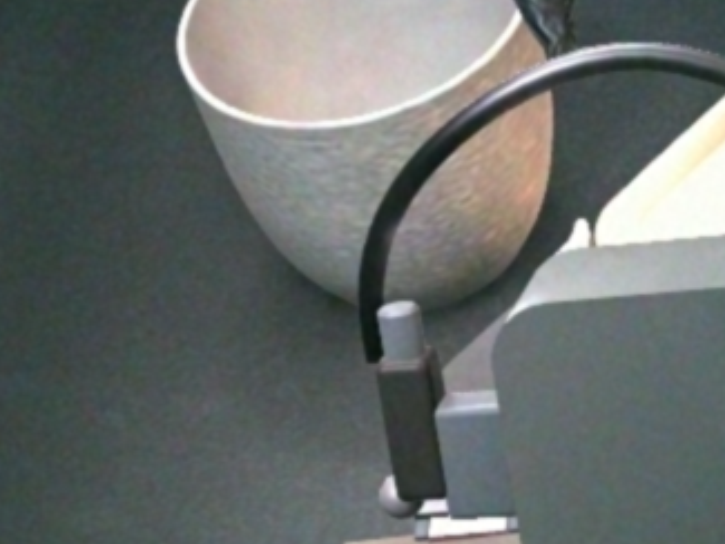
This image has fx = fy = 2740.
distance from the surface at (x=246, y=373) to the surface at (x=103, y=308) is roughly 2.9 inches
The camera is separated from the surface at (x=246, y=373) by 38.2 inches.
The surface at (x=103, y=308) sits 39.8 inches from the camera.
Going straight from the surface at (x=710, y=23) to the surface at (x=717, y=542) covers 27.2 inches.
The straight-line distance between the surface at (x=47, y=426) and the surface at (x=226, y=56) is 5.7 inches.
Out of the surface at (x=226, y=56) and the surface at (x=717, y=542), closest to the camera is the surface at (x=717, y=542).
